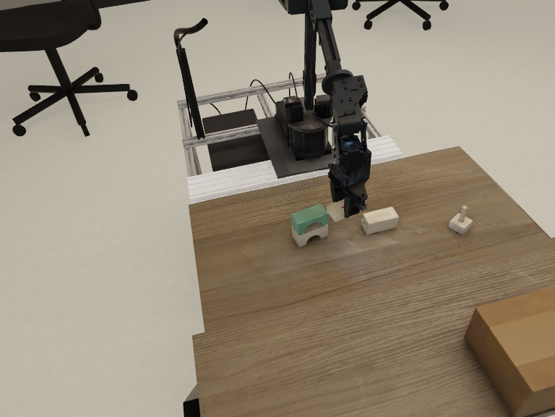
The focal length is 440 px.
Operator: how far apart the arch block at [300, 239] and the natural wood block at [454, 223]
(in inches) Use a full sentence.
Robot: The arch block at [300, 239] and the natural wood block at [454, 223] sit about 11.2 in from each other.
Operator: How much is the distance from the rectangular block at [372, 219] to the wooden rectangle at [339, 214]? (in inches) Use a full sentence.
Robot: The distance separating the rectangular block at [372, 219] and the wooden rectangle at [339, 214] is roughly 4.5 in.
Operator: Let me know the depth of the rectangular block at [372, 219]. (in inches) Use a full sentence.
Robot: The distance from the camera to the rectangular block at [372, 219] comes out to 32.2 in.
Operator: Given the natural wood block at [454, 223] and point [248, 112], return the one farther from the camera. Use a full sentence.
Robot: In terms of distance to the camera, between the natural wood block at [454, 223] and point [248, 112] the larger belongs to point [248, 112].
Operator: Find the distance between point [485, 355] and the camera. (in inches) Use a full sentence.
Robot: From the viewpoint of this photo, point [485, 355] is 18.9 in away.
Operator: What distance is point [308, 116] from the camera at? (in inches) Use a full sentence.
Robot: Point [308, 116] appears at a camera distance of 39.1 in.
